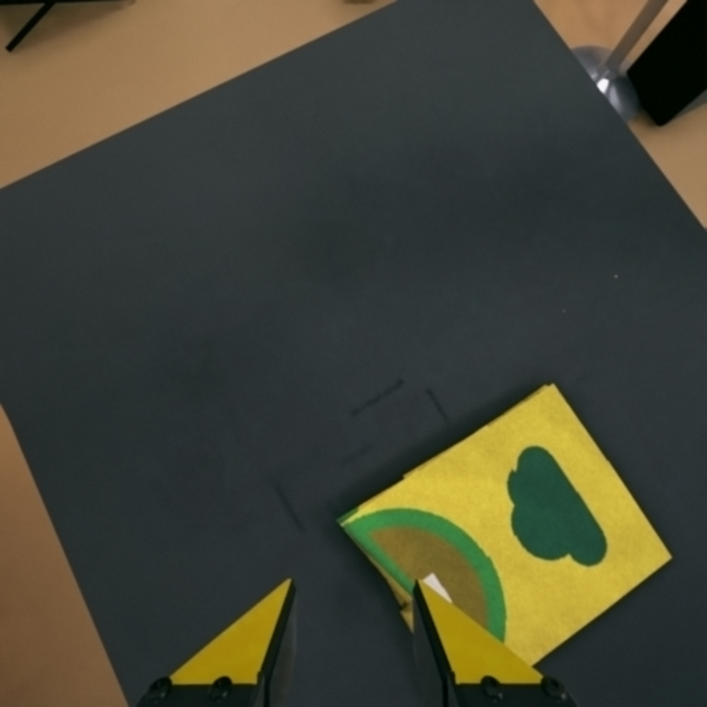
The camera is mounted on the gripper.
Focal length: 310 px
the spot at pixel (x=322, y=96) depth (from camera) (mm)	334
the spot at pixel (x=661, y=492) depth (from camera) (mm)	272
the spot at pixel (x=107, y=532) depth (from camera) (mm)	263
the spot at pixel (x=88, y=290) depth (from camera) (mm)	297
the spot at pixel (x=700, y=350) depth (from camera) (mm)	293
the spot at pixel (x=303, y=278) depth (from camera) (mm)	301
